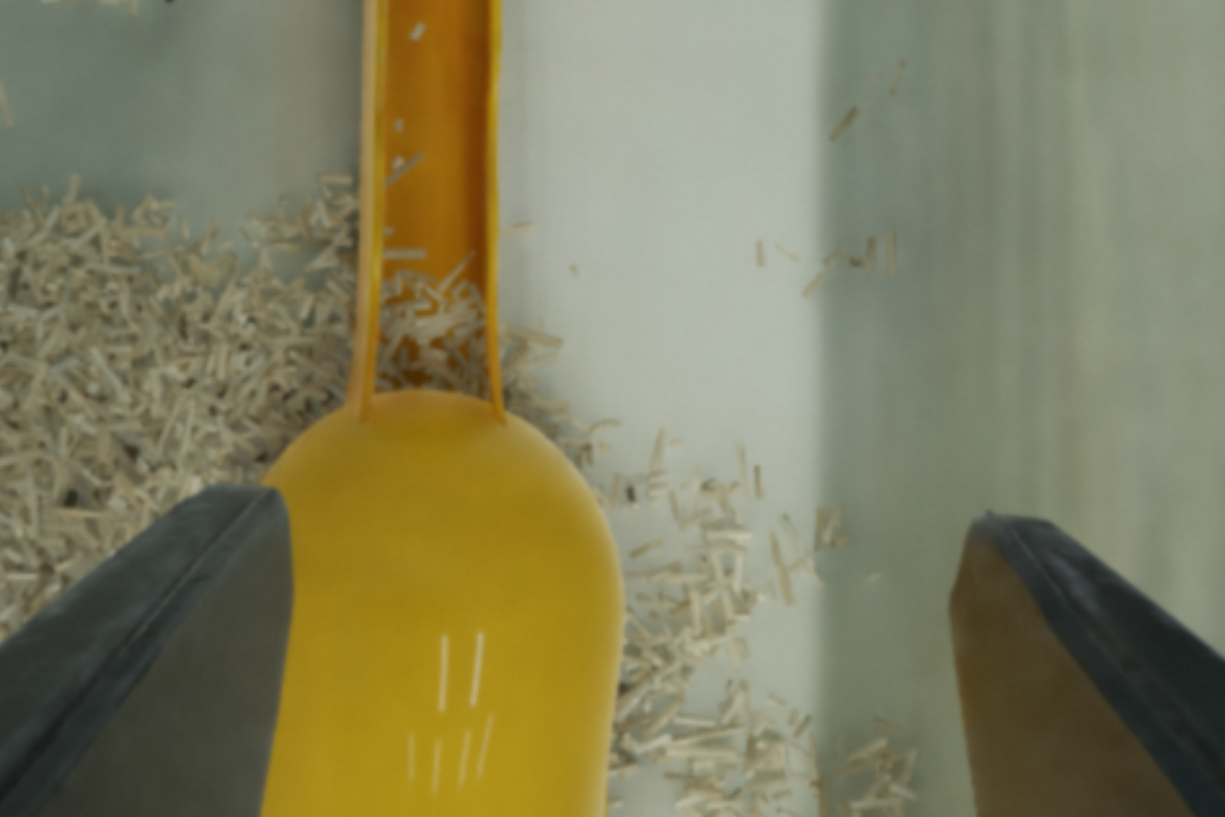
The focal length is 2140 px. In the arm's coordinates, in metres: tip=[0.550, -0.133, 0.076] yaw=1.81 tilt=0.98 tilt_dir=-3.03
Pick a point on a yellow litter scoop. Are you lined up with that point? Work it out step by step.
Yellow litter scoop: pixel (396, 683)
Where the gripper would land if it went straight down: (416, 484)
Error right in the image ≈ -0.002 m
Error up in the image ≈ -0.026 m
Image right, in the arm's axes = (cos(yaw), sin(yaw)) = (cos(1.81), sin(1.81)) = (-0.237, 0.972)
Image up, in the arm's axes = (-sin(yaw), cos(yaw)) = (-0.972, -0.237)
Move = error right × image right + error up × image up = -0.002 × (-0.237, 0.972) + (-0.026) × (-0.972, -0.237) = (0.026, 0.004) m
Target = tip + move = (0.550, -0.133) + (0.026, 0.004) = (0.576, -0.129) m
Distance to move = √(0.026² + 0.004²) = 0.026 m
Lined up (within 0.02 m)? 0.026 ≥ 0.02, so no
